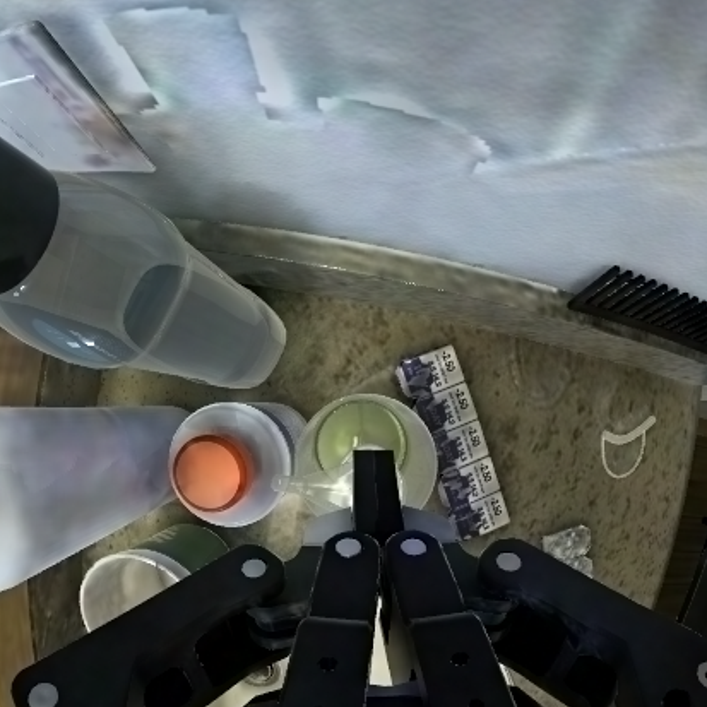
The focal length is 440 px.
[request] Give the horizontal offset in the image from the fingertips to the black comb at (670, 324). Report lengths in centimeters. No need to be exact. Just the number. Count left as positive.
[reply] -20
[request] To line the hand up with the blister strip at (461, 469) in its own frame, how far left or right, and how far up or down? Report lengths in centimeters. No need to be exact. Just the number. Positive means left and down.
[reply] (-8, 10)
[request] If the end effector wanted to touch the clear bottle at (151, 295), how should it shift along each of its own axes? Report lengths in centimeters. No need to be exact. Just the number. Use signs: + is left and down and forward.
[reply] (8, -5, 3)
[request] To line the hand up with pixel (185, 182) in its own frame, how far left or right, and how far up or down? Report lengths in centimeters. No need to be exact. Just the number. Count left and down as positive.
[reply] (10, -10)
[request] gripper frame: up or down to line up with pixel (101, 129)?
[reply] up
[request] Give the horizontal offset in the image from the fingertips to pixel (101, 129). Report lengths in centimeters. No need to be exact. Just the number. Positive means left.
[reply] 12
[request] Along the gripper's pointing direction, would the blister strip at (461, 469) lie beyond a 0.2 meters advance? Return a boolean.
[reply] false
